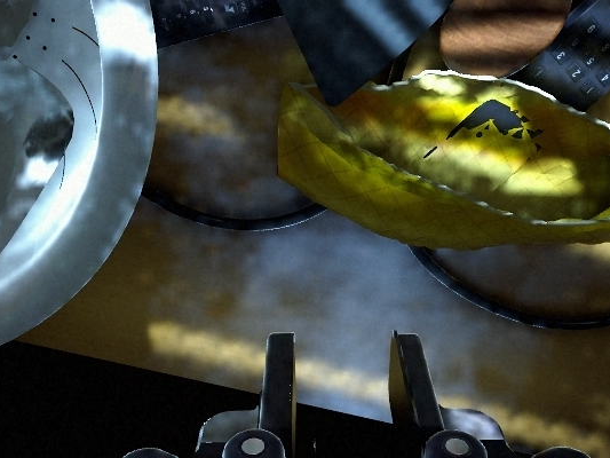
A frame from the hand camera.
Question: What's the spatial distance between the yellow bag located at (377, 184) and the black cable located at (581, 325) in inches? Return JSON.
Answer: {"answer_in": 7}

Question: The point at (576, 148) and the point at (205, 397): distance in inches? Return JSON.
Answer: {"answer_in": 47}

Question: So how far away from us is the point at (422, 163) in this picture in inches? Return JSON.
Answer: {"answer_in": 15}

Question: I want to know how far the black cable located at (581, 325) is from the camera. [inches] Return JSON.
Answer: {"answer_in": 18}

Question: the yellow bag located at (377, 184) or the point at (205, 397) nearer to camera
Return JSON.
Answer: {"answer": "yellow bag located at (377, 184)"}

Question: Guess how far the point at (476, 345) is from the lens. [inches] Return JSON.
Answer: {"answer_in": 19}

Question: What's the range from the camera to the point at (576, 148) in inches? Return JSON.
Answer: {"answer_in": 15}

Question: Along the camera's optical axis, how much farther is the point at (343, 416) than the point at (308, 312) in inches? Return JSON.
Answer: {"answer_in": 13}

